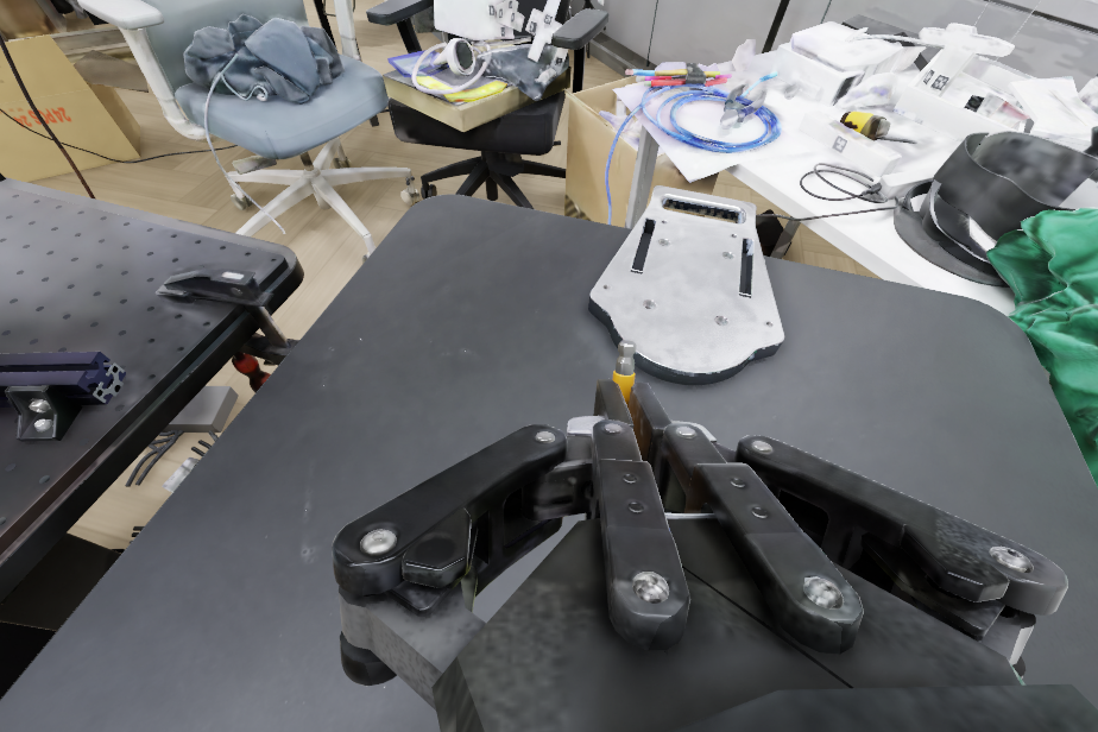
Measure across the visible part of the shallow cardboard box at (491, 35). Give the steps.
True span ≈ 43.1 cm
Endpoints: (433, 6), (570, 75)
Span in pixels = √((570 - 433)² + (75 - 6)²) = 153 px
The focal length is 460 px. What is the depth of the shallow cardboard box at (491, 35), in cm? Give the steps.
Depth = focal length · true span / span in pixels = 460 · 43.1 / 153 = 129.6 cm
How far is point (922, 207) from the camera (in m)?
0.630
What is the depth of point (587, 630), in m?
0.066
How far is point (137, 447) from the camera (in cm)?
36.2
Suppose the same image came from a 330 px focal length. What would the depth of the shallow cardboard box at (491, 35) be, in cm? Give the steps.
Depth = focal length · true span / span in pixels = 330 · 43.1 / 153 = 93.0 cm
